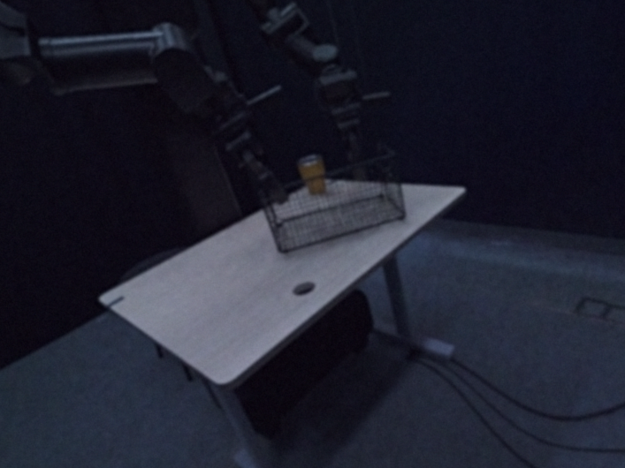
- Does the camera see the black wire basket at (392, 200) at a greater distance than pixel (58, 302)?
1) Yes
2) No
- 2)
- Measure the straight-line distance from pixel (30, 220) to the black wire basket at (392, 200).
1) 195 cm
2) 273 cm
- 1)
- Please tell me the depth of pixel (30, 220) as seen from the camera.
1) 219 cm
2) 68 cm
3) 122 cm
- 1)
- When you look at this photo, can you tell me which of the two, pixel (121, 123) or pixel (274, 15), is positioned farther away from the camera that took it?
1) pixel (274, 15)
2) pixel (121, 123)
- 2)
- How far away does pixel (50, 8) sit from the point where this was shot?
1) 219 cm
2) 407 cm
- 1)
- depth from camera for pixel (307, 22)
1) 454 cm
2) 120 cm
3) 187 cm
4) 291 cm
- 2)
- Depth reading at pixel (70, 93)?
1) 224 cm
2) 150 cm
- 1)
